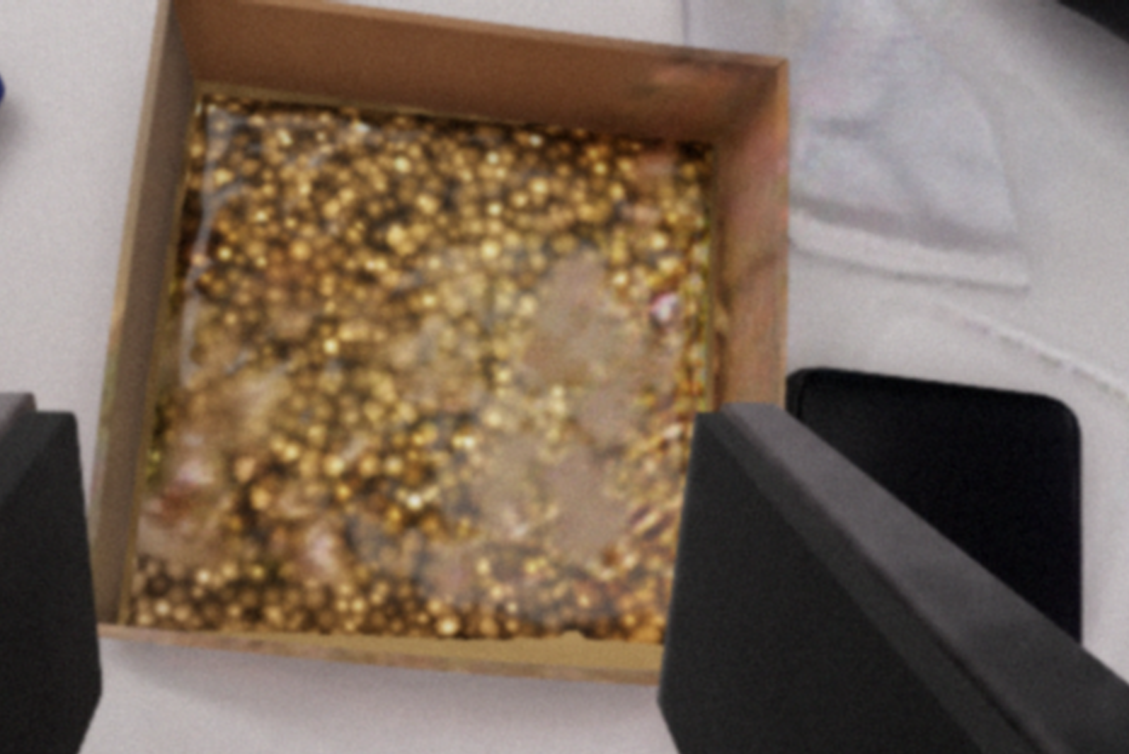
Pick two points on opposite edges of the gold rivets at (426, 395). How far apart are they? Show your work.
Actual span ~ 13.2 cm
Edge pixels: (403, 637), (453, 119)
Apparent span = sqrt((453 - 403)**2 + (637 - 119)**2) = 520 px
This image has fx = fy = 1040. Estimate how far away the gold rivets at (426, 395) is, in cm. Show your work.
Depth = focal length * actual span / apparent span = 1040 * 13.2 / 520 = 26.4 cm
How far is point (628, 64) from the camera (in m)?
0.247
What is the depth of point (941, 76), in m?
0.292
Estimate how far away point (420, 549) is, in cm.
25.1
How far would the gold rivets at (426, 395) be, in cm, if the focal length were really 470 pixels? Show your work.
Depth = focal length * actual span / apparent span = 470 * 13.2 / 520 = 11.9 cm
